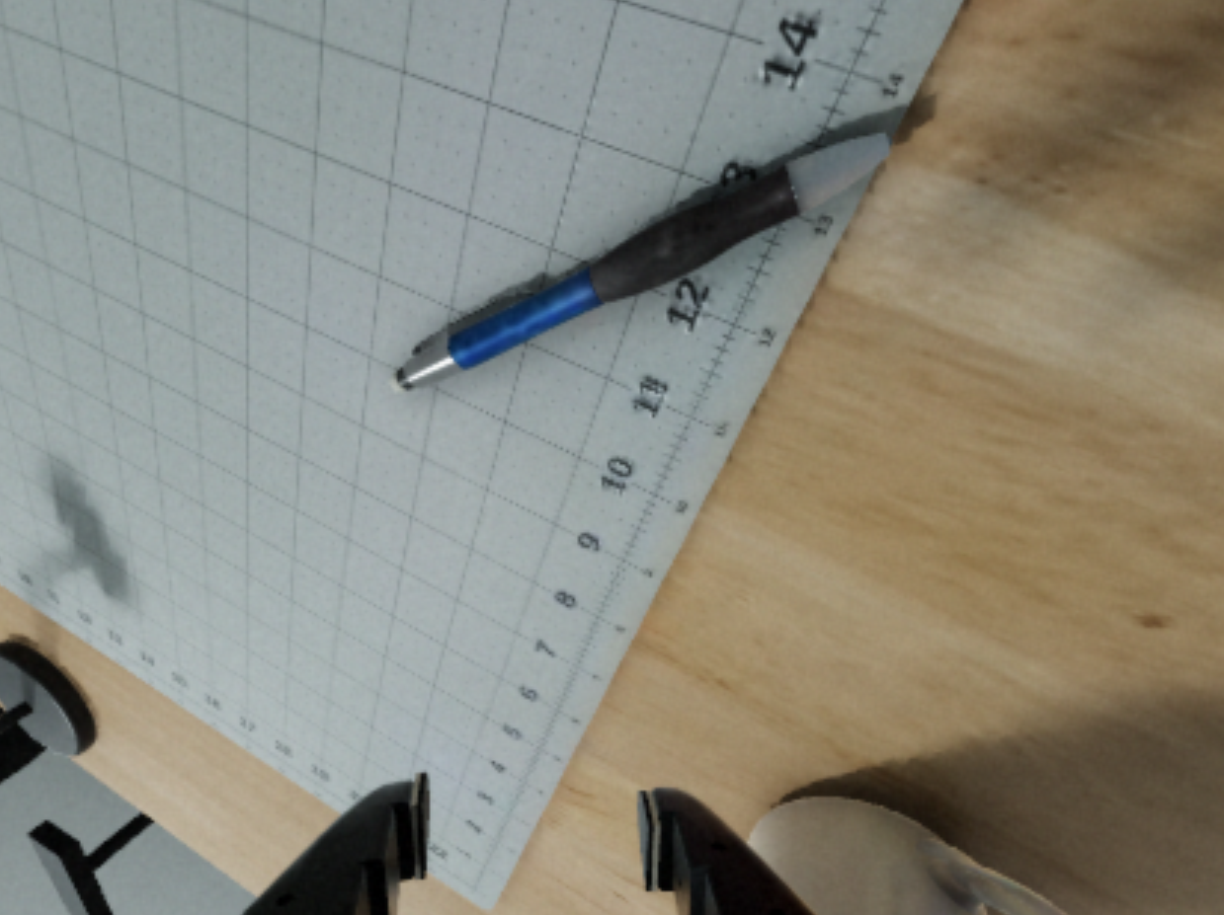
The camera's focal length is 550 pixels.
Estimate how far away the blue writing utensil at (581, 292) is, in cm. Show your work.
Actual size ≈ 13.2 cm
Edge pixels: (391, 386), (891, 140)
Apparent size = √((891 − 391)² + (386 − 140)²) = 557 px
Distance from the camera = focal length × actual size ÷ apparent size = 550 × 13.2 ÷ 557 = 13.0 cm
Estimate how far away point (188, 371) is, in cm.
21.2
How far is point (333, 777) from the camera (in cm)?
29.6
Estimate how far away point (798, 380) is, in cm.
13.5
